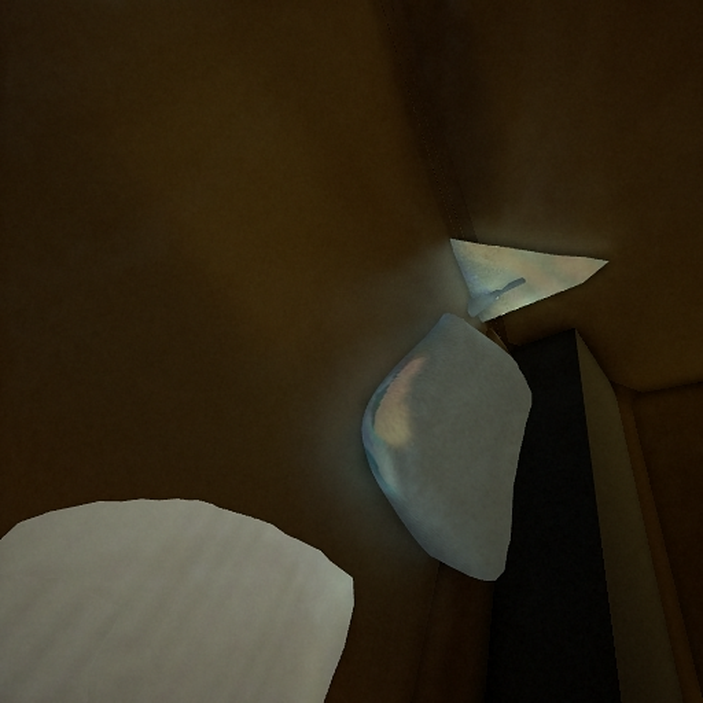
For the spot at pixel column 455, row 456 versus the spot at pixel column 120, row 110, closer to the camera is the spot at pixel column 120, row 110.
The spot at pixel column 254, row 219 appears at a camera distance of 126 millimetres.
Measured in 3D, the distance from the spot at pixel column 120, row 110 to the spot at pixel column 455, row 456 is 174 millimetres.
